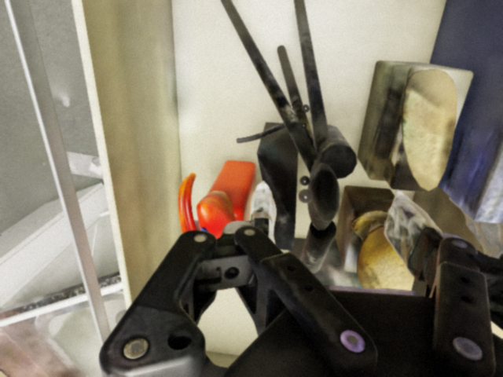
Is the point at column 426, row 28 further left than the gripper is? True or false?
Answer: false
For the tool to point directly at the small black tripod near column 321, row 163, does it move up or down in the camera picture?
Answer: up
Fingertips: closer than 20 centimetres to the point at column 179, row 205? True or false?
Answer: true
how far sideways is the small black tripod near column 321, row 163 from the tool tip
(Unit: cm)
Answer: left 0.2 centimetres
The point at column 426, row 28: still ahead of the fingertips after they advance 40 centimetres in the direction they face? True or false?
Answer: false
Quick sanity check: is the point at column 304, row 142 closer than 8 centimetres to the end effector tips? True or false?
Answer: true
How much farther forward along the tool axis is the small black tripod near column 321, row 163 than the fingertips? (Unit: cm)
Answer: 1.3 centimetres
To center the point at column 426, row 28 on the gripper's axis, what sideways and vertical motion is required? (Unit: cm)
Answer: right 13.0 centimetres, then up 10.2 centimetres
